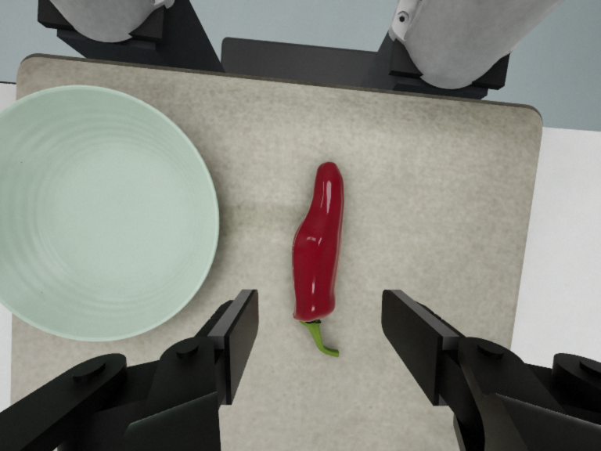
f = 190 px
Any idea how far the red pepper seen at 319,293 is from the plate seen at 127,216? roughly 18.3 cm
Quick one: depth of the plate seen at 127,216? Close to 17.6 cm.
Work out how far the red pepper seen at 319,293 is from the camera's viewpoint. 15.3 cm, roughly.
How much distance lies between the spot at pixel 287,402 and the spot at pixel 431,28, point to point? Around 46.1 cm, point to point.
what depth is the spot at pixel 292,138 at It's roughly 18.0 cm from the lens.
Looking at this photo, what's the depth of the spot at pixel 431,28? I'd say 24.4 cm.
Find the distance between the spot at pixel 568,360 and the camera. The depth is 4.7 cm.
